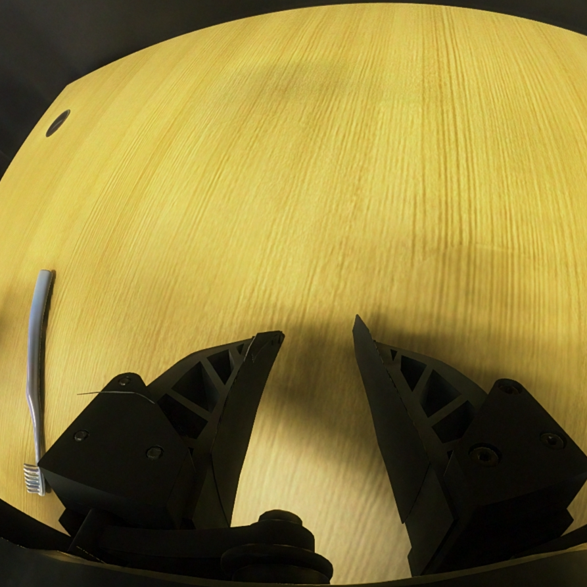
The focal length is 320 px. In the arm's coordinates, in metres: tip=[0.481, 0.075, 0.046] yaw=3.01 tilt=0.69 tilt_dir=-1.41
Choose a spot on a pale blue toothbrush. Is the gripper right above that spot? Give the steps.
Pale blue toothbrush: at (43, 294)
Where the gripper would land: (328, 343)
Offset right in the image ≈ -0.240 m
Offset up in the image ≈ 0.033 m
Image right, in the arm's axes = (cos(yaw), sin(yaw)) = (cos(3.01), sin(3.01)) = (-0.991, 0.131)
Image up, in the arm's axes = (-sin(yaw), cos(yaw)) = (-0.131, -0.991)
Move = offset right * image right + offset up * image up = -0.240 * (-0.991, 0.131) + 0.033 * (-0.131, -0.991) = (0.234, -0.064) m
New position = tip + move = (0.481, 0.075) + (0.234, -0.064) = (0.715, 0.011) m
Length of the move = sqrt(0.234^2 + (-0.064)^2) = 0.243 m
Lined up (within 0.02 m)? 0.243 >= 0.02, so no
